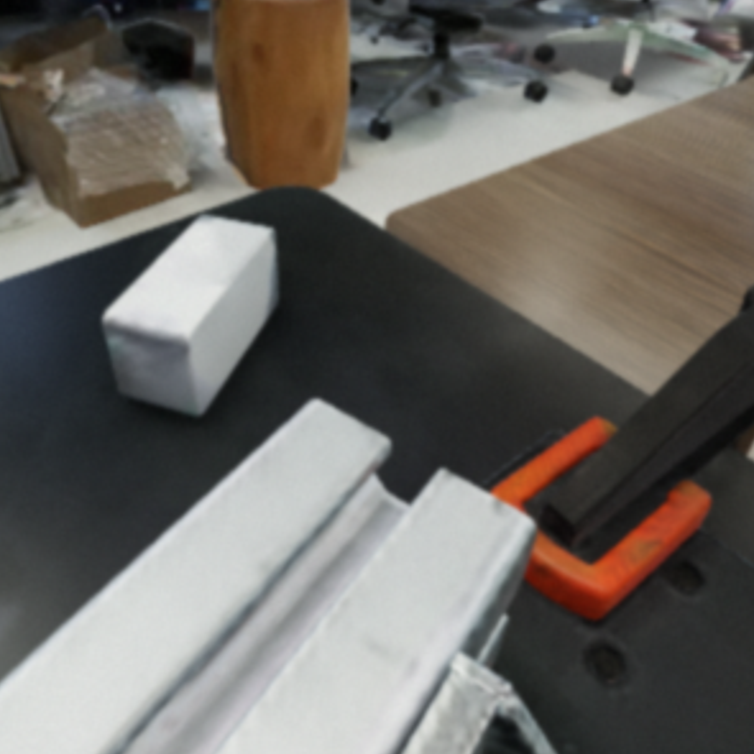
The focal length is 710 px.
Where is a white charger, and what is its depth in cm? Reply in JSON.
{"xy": [172, 341], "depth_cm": 16.2}
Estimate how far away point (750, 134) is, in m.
0.413
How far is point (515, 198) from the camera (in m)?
0.344
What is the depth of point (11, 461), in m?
0.167
